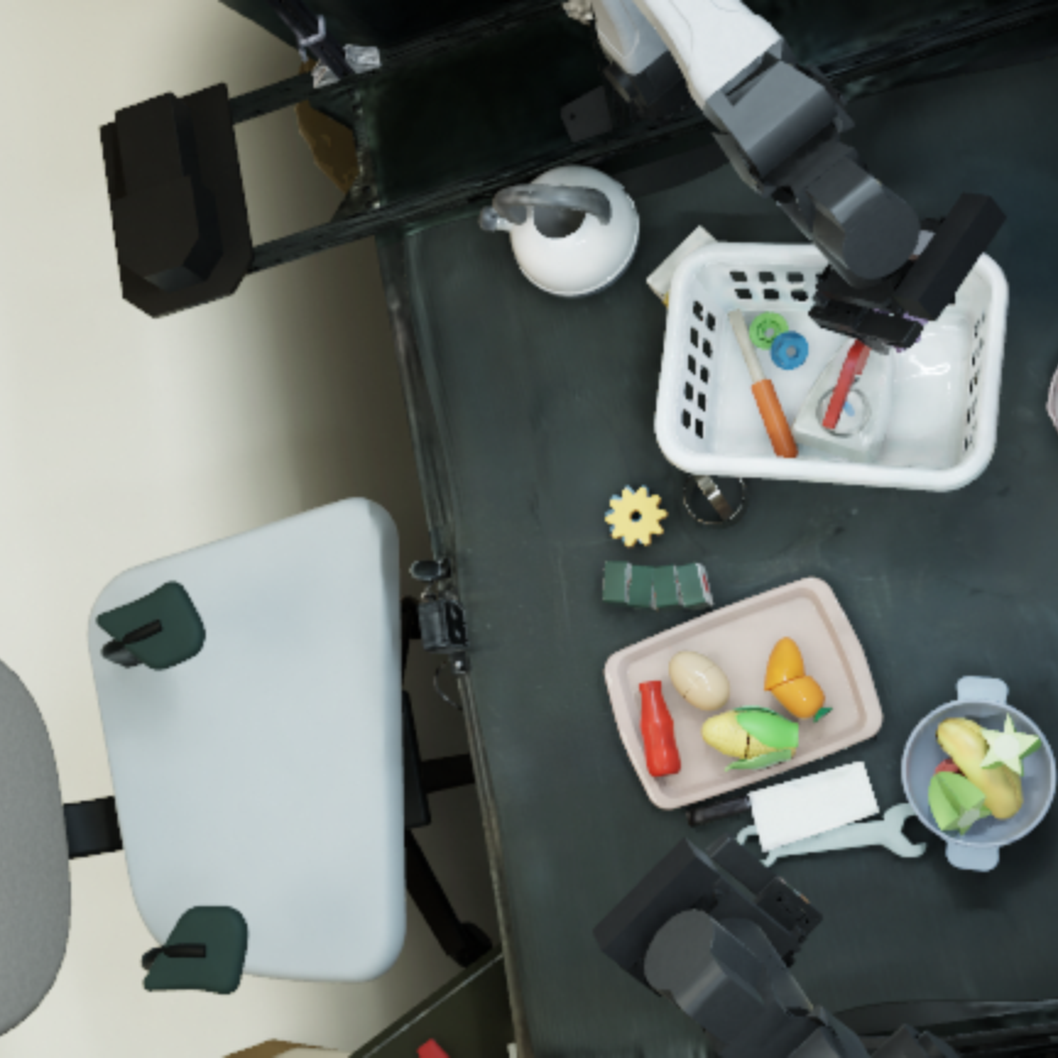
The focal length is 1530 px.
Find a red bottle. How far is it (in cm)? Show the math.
Pixel: (657, 713)
Edges: (647, 681), (666, 775)
Span in pixels = sqrt((666 - 647)**2 + (775 - 681)**2) = 96 px
True span ~ 8.5 cm
Depth = focal length * true span / span in pixels = 1530 * 8.5 / 96 = 135.5 cm
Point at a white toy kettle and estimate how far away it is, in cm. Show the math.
Pixel: (544, 221)
Edges: (520, 269), (617, 182)
Span in pixels = sqrt((617 - 520)**2 + (269 - 182)**2) = 130 px
True span ~ 12.0 cm
Depth = focal length * true span / span in pixels = 1530 * 12.0 / 130 = 141.2 cm
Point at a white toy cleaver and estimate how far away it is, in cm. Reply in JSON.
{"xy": [799, 816], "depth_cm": 131.7}
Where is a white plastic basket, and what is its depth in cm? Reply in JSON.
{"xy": [941, 363], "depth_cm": 134.6}
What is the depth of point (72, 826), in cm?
192.8
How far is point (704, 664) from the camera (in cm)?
133.8
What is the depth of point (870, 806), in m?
1.298
